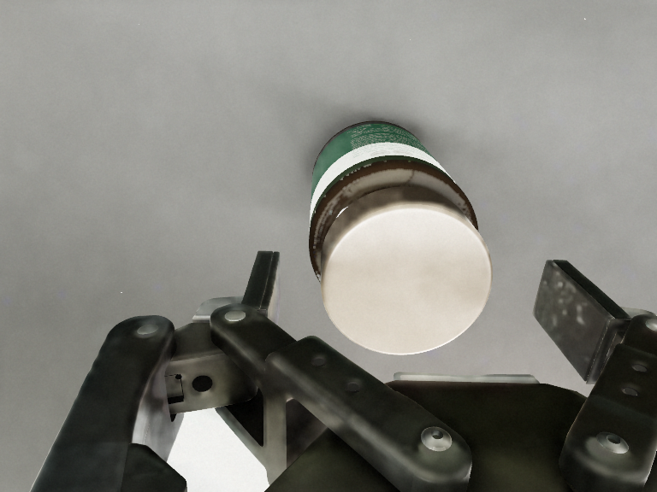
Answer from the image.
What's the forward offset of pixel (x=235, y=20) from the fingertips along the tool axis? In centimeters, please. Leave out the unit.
9.5
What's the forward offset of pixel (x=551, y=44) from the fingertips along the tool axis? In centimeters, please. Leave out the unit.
9.6
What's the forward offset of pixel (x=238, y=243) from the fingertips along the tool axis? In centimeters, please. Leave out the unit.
9.7
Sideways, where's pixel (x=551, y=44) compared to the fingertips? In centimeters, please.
8.2 to the right
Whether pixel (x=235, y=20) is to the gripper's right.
No.
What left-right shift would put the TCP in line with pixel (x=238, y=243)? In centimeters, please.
7.6 to the left
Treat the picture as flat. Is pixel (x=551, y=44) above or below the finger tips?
Above.
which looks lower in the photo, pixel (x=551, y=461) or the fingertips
Pixel (x=551, y=461).
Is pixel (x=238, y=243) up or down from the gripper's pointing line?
down
